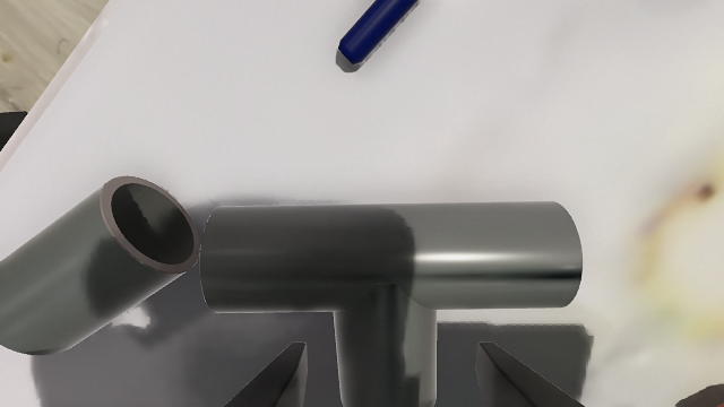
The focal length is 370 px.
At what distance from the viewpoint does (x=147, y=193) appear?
0.109m

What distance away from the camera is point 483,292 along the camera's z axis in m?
0.092

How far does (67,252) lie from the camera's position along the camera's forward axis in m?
0.088

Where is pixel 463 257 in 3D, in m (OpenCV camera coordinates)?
(0.024, 0.013, 0.090)

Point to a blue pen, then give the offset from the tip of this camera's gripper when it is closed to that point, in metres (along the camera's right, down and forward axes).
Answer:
(373,31), offset (-0.006, -0.089, -0.015)

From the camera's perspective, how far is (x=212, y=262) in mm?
90

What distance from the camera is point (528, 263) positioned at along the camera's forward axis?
3.52 inches

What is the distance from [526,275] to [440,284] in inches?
0.82

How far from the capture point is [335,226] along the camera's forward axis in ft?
0.304

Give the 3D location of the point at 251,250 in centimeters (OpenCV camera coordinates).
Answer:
(-2.7, 1.1, 9.0)

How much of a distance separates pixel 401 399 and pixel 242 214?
6.5cm

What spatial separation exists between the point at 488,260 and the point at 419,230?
0.059ft

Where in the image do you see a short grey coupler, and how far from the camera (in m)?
(83, 286), 0.089 m

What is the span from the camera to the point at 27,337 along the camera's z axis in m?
0.094

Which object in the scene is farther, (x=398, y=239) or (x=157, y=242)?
(x=157, y=242)

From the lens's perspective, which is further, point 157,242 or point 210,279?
point 157,242

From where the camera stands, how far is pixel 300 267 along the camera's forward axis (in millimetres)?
90
